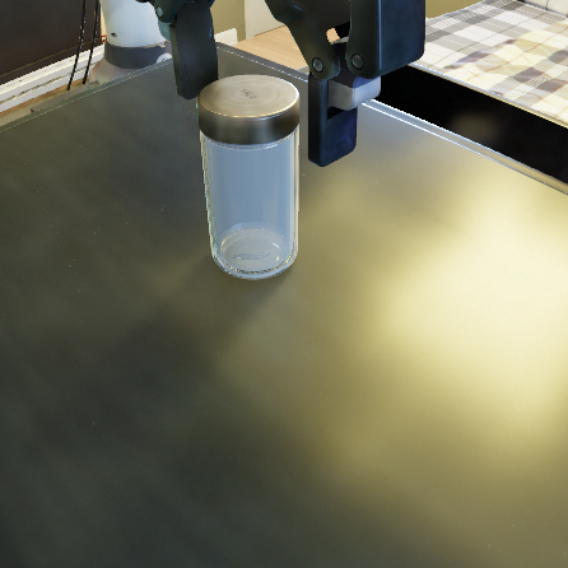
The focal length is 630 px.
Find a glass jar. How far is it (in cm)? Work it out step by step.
Location: (254, 248)
Opposite edges: (207, 206), (297, 202)
Size in pixels = sqrt((297 - 207)^2 + (206 - 202)^2) = 90 px
Actual size ≈ 4.2 cm
Depth = focal length * actual size / size in pixels = 630 * 4.2 / 90 = 29.4 cm
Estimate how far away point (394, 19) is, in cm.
18.6
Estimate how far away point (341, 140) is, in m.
0.240
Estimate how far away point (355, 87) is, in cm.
21.0
